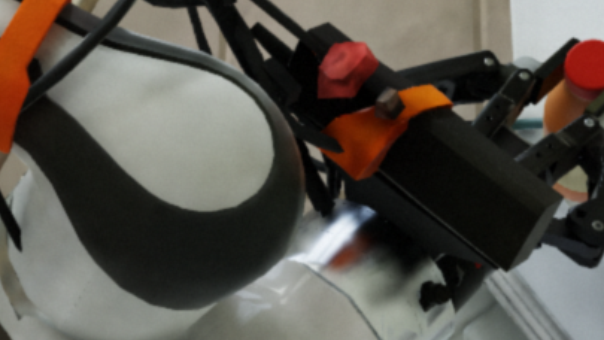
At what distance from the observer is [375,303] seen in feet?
2.773

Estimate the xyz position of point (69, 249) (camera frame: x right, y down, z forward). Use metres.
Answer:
(-0.090, 0.031, 0.765)

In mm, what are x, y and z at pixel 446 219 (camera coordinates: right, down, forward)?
(61, 21, 837)

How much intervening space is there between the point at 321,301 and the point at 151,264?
120 millimetres

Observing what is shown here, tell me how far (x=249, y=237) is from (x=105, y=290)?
0.065m

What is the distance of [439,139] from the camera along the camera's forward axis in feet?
2.713

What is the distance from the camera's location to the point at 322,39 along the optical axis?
0.850m

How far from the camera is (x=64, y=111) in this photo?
2.427 ft

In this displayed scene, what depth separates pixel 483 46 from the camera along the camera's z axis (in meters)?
2.314

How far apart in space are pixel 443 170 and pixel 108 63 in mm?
160

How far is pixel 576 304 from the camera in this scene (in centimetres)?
115.7

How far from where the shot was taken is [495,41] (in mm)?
2315

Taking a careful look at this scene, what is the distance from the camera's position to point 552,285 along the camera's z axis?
116.2 cm

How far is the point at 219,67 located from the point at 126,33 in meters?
0.039

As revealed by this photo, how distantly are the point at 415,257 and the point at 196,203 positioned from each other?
0.517ft

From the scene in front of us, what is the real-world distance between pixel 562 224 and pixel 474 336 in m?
0.294

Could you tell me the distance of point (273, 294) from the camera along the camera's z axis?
0.842 meters

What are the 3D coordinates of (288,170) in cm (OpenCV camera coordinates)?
(-0.5, 0.0, 76.3)
